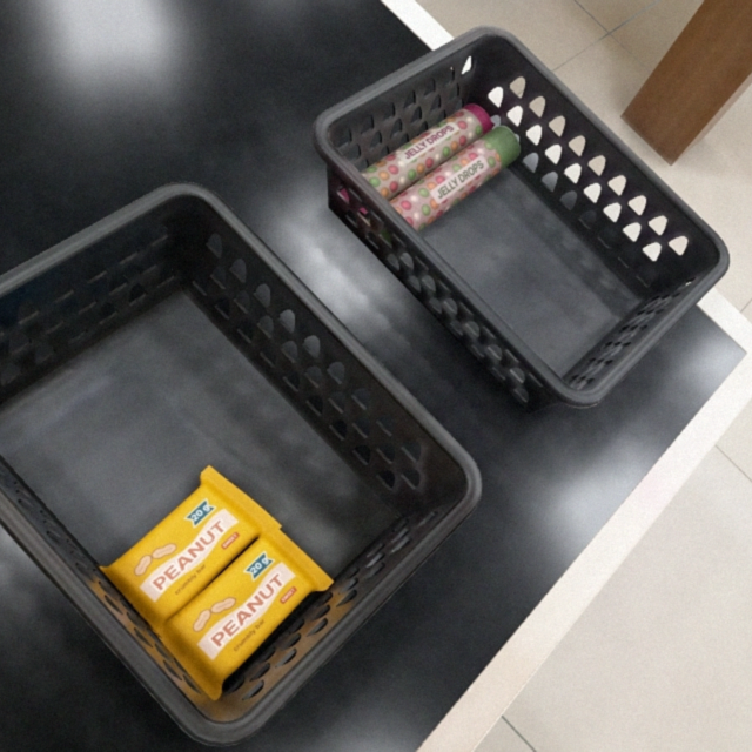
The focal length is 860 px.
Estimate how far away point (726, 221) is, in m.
1.763
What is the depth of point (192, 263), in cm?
41.5
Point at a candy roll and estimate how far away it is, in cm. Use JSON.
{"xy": [483, 155], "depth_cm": 50.4}
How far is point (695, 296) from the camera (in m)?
0.455
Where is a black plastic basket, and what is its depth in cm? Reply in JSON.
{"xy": [67, 442], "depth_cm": 38.1}
